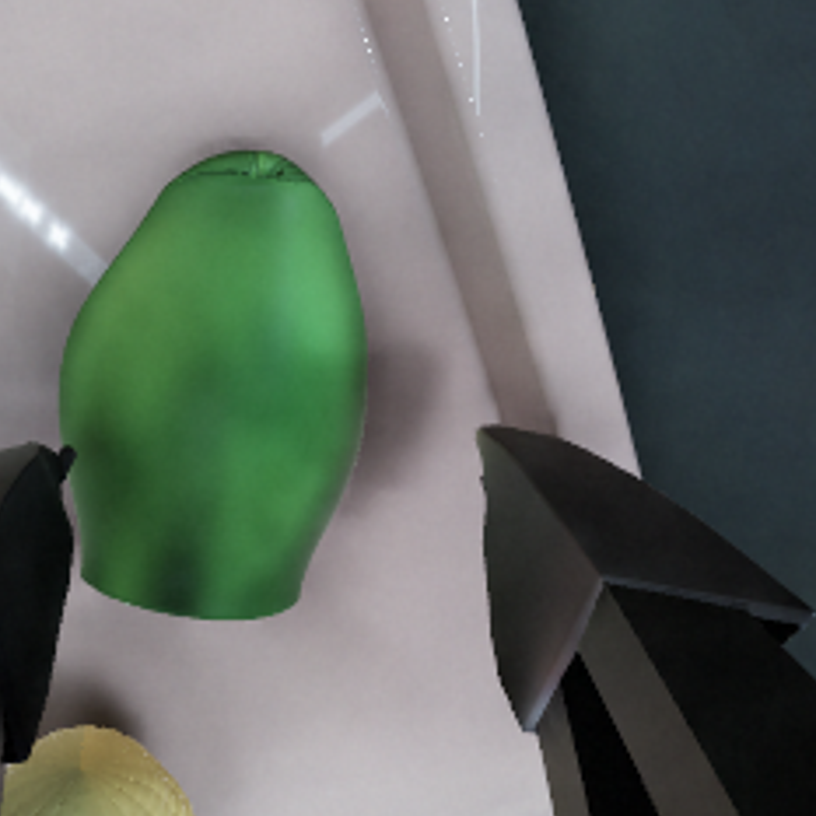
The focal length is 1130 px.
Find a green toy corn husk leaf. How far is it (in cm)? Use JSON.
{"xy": [190, 495], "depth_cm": 12.1}
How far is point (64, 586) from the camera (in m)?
0.114
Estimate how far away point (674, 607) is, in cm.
8.5
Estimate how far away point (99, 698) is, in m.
0.156
